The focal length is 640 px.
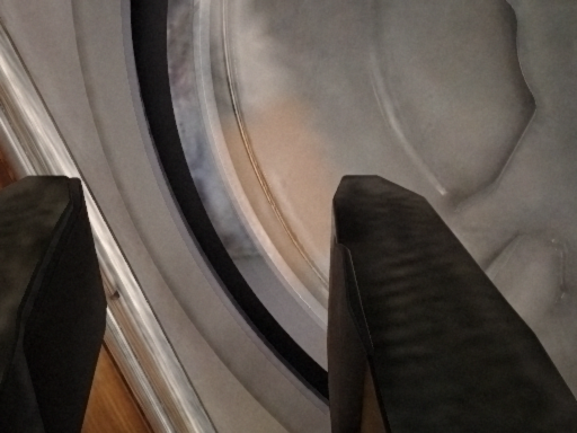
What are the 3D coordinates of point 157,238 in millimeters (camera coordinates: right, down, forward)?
(-43, 7, 209)

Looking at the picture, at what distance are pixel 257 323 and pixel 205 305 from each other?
0.072ft

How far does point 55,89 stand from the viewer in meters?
0.25

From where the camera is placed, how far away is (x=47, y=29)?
0.23 m

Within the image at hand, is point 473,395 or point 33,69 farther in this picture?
point 33,69

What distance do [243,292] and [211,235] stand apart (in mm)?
23

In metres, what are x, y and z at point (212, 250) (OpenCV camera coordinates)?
(-0.026, 0.012, 0.222)

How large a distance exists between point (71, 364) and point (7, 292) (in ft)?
0.05

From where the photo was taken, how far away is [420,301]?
0.06 meters

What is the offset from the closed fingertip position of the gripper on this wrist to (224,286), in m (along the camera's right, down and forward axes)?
(-0.013, 0.018, 0.135)

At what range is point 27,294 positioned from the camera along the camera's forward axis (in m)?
0.06

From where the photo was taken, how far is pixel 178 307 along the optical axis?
268 mm

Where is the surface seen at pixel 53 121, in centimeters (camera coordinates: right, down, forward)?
(-9.5, -3.9, 26.1)

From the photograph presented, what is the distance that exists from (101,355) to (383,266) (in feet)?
0.89

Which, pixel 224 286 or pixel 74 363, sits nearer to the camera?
pixel 74 363

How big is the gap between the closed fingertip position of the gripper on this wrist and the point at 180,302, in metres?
0.13

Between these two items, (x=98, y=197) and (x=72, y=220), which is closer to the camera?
(x=72, y=220)

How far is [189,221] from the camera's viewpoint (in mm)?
222

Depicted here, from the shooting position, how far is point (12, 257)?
0.07 meters

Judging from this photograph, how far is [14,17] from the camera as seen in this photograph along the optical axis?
0.798 feet

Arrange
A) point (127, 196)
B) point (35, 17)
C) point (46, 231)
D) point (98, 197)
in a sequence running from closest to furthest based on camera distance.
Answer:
point (46, 231) → point (127, 196) → point (35, 17) → point (98, 197)

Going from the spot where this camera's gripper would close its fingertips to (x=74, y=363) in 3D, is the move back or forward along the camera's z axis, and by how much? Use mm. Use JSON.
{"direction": "back", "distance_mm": 18}

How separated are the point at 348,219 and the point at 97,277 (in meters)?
0.04

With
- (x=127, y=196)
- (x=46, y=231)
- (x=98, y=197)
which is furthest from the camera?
(x=98, y=197)

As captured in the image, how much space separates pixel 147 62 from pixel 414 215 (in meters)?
0.15

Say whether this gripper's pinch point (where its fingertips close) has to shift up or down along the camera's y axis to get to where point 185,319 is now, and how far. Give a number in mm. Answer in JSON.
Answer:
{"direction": "down", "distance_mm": 37}

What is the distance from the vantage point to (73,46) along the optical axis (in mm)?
228
